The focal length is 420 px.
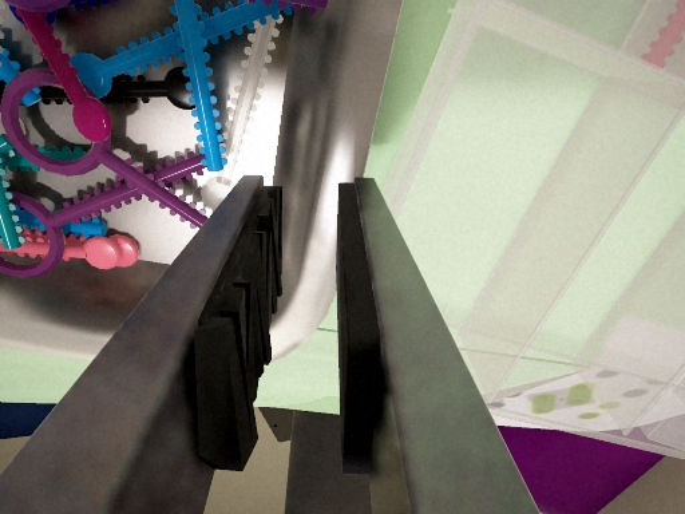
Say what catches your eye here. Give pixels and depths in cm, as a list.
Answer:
- pink ligature stick (103,257): 13.1 cm
- light blue ligature stick (213,162): 11.5 cm
- plum ring ligature stick (87,206): 12.1 cm
- purple ring ligature stick (149,184): 11.7 cm

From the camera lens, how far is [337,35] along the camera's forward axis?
0.093 m

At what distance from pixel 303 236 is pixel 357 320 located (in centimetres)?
7.6

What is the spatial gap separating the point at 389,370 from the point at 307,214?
0.266 ft

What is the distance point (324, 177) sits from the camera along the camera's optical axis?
105mm

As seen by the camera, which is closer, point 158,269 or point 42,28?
point 42,28

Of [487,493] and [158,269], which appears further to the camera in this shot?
[158,269]

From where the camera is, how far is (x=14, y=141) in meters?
0.111

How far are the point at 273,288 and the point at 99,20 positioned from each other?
90 mm

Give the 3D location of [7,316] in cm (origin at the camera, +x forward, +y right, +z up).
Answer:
(12.1, -9.6, -1.7)

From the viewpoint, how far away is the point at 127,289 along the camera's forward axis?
0.136 metres

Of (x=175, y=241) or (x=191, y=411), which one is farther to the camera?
(x=175, y=241)

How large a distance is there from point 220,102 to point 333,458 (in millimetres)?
566

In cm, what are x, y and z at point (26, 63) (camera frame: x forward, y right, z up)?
(11.2, -8.3, 5.1)

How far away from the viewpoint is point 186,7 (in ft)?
0.313

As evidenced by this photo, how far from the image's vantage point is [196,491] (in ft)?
0.132

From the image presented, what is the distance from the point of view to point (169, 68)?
0.373 feet

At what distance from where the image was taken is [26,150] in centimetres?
11.2
